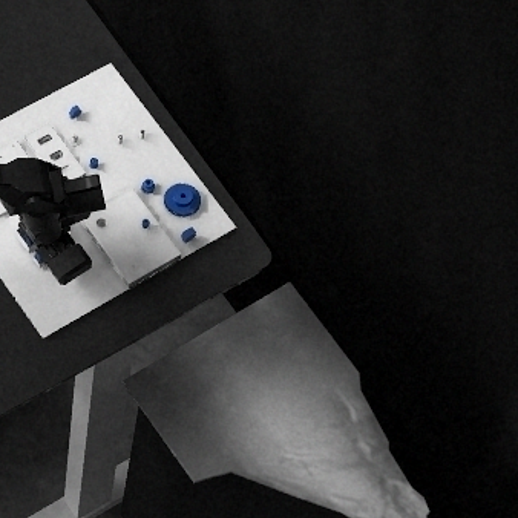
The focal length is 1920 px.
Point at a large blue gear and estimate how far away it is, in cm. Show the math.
Location: (184, 203)
Opposite edges: (164, 197), (200, 203)
Size in the image = √((200 - 164)² + (203 - 197)²) = 36 px
Real size ≈ 6.3 cm
Depth = focal length × real size / size in the image = 1920 × 6.3 / 36 = 336.0 cm
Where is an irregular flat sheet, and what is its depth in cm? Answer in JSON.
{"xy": [250, 413], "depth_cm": 329.7}
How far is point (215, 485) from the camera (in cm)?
333.5
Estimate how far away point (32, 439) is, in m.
3.952
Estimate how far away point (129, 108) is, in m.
3.314
